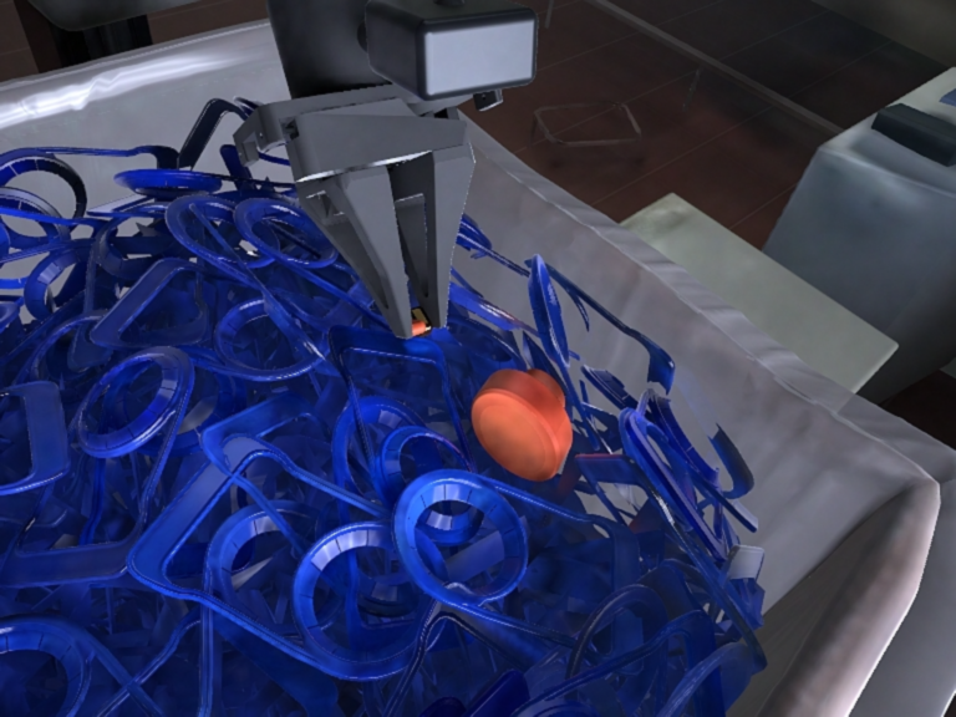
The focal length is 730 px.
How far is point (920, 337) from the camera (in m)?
1.36
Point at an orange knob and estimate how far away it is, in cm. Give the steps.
Pixel: (530, 410)
Opposite edges: (479, 389), (568, 449)
Size in the image = √((568 - 479)² + (449 - 389)²) = 107 px
Real size ≈ 5.4 cm
Depth = focal length × real size / size in the image = 730 × 5.4 / 107 = 36.8 cm
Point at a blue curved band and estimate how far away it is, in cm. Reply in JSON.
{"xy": [106, 260], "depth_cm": 41.7}
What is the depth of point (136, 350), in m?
0.36
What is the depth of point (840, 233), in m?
1.11
